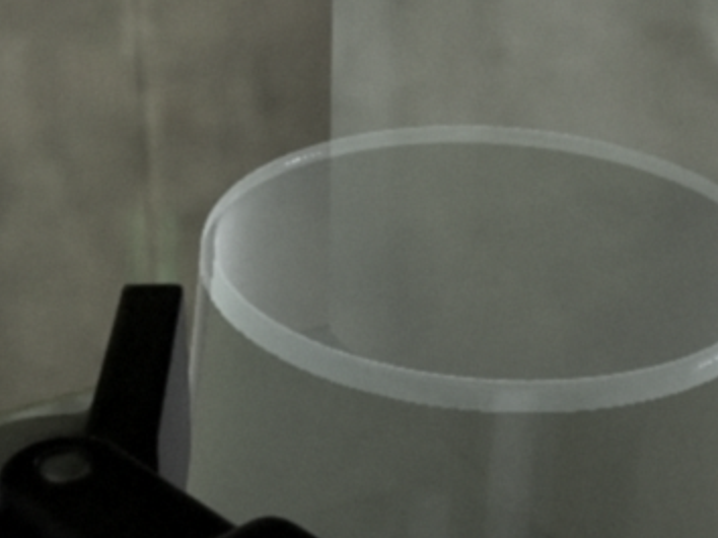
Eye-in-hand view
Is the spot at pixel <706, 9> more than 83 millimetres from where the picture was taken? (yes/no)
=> Yes.
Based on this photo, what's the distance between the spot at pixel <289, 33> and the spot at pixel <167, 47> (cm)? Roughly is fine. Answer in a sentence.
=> The direct distance between the spot at pixel <289, 33> and the spot at pixel <167, 47> works out to 3 centimetres.
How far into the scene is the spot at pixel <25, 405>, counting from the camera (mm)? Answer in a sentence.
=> The spot at pixel <25, 405> lies at roughly 316 millimetres from the camera.
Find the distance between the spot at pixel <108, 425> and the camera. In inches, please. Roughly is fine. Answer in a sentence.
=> Looking through the camera, the spot at pixel <108, 425> is about 5 inches away.
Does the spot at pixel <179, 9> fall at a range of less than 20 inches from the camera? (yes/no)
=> Yes.
